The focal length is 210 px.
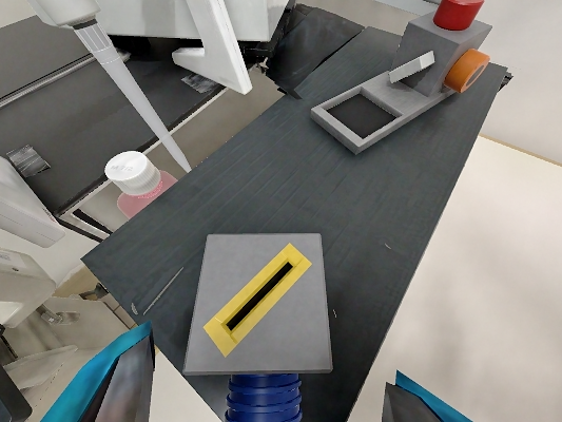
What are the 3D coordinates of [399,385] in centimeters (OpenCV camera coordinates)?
(5.3, 7.8, 9.3)

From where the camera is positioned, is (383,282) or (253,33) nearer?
(383,282)

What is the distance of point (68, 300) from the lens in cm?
27.8

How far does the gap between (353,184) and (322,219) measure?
5.8cm

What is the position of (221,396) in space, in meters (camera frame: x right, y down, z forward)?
(-0.040, 0.129, 0.150)

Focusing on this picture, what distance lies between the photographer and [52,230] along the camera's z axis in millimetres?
199

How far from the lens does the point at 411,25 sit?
252mm

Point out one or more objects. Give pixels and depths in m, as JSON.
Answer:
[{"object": "cube", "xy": [273, 308], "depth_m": 0.111}, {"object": "white pipette", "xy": [98, 44], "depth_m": 0.166}, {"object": "bottle cap", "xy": [132, 174], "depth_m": 0.214}, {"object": "grey rectangular apparatus", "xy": [431, 66], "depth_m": 0.256}]

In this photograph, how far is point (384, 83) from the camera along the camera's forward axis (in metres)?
0.296

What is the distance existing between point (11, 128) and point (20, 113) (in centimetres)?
3.1

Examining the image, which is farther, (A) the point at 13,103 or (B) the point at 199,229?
(A) the point at 13,103

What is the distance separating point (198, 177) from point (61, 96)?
278mm

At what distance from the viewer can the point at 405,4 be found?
0.337 m

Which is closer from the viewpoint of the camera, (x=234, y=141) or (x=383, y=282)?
(x=383, y=282)

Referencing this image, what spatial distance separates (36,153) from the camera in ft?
0.871

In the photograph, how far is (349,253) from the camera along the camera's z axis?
0.639ft

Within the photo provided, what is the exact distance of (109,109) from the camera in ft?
1.010
